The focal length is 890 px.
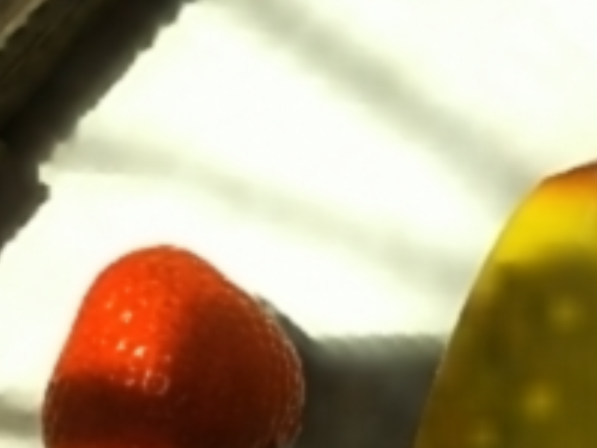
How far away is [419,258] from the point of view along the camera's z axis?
0.175 meters

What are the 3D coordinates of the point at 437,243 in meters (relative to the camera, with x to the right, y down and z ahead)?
(0.028, 0.004, 0.175)

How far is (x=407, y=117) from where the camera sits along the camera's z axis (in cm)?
18.0

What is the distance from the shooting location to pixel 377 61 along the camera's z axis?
0.602 ft

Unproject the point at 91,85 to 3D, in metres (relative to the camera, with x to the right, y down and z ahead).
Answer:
(-0.040, -0.028, 0.193)

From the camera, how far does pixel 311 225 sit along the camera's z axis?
0.180 m

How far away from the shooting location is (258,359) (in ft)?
0.472

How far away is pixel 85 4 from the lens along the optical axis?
7.40 inches

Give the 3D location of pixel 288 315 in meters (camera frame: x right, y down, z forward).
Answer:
(-0.001, 0.018, 0.178)

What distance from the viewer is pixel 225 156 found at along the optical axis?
18.6 cm

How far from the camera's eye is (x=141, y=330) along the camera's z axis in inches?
5.49

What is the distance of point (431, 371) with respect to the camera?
170 millimetres
